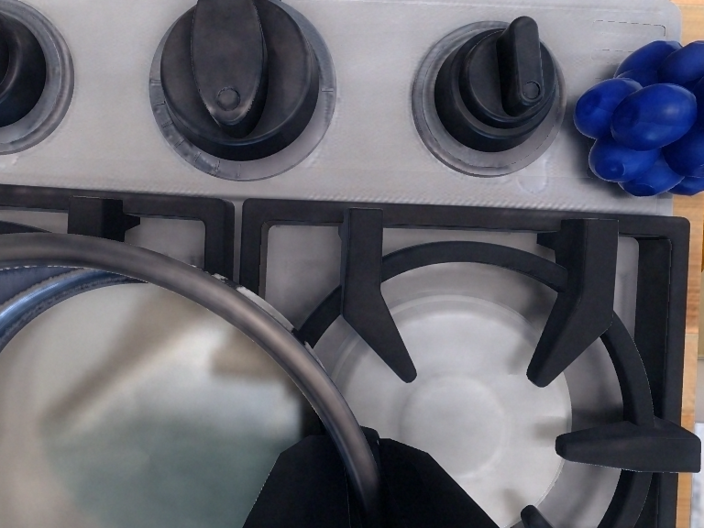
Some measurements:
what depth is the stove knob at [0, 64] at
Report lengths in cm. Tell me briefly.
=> Estimated at 8.9 cm.
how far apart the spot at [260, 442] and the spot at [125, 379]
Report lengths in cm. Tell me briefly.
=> Approximately 3.3 cm.
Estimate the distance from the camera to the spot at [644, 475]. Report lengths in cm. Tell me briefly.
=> Maybe 11.0 cm.
